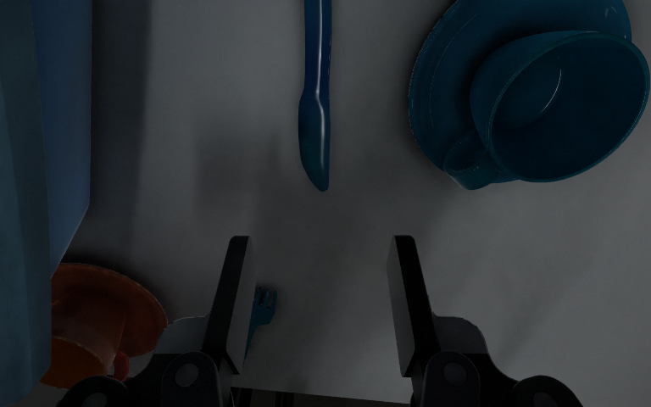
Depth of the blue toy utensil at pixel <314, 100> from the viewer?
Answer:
Approximately 17.4 cm.
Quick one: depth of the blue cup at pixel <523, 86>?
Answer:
The depth is 16.7 cm.
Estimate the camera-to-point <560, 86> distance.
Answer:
Looks like 16.6 cm.
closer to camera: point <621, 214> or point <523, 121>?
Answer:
Pretty sure it's point <523, 121>.
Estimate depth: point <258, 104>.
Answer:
17.9 cm or so.
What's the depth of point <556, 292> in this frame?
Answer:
Roughly 25.2 cm.
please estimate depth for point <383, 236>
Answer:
Estimated at 22.5 cm.
